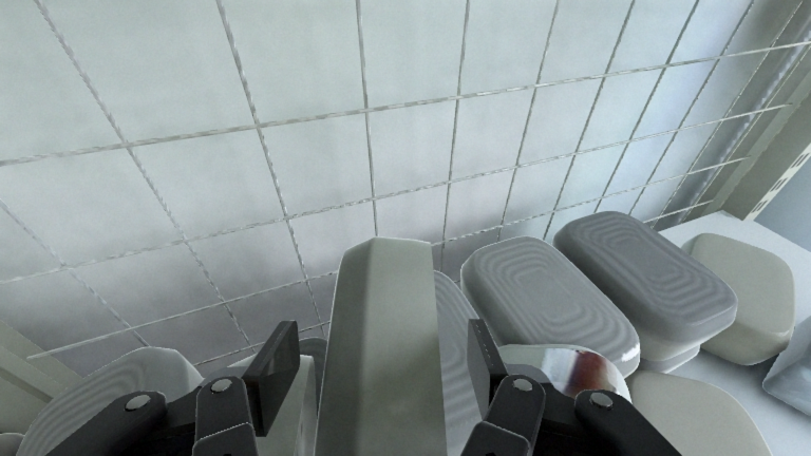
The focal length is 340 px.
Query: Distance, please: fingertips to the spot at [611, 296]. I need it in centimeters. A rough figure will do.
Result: 20 centimetres
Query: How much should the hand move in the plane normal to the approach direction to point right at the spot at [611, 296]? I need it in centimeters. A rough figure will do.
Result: 16 centimetres right; 3 centimetres down
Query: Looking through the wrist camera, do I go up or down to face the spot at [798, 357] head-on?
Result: down
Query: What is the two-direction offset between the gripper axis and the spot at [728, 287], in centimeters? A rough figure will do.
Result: 25 centimetres right; 2 centimetres down
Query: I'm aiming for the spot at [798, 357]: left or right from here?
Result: right
